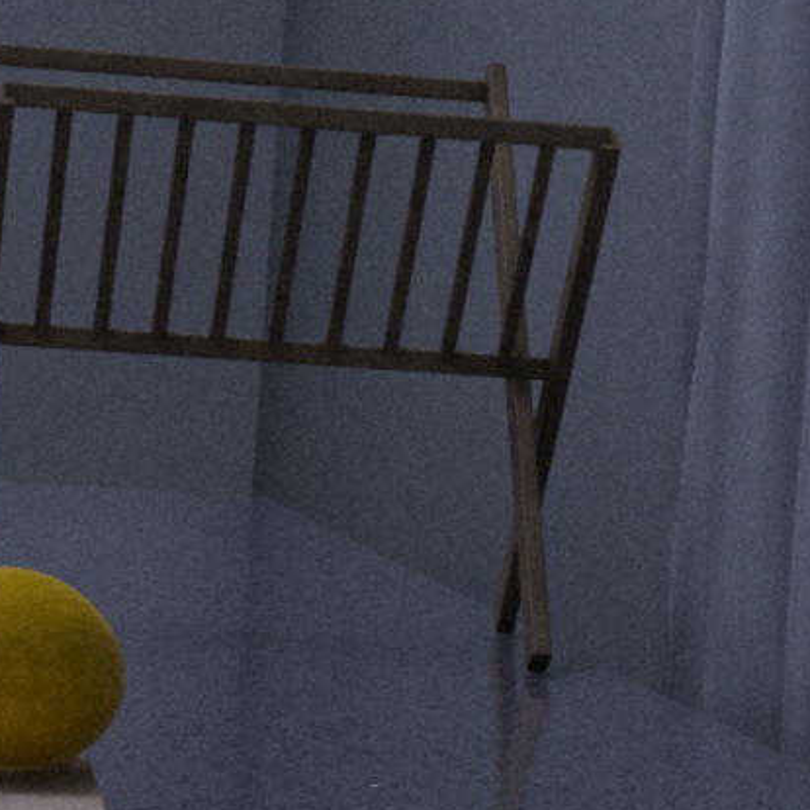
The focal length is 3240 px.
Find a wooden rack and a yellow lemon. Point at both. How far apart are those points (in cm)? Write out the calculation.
Wooden rack: pixel (509, 360), depth ~ 167.5 cm
Yellow lemon: pixel (34, 656), depth ~ 101.9 cm
Difference across the image ~ 21.6 cm
Depth difference = 167.5 - 101.9 = 65.6 cm
Straight-line distance = sqrt(difference across the image**2 + depth difference**2) = sqrt(21.6**2 + 65.6**2) = 69.1 cm
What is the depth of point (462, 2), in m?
2.866
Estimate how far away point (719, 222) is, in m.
1.536
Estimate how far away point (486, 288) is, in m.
2.674
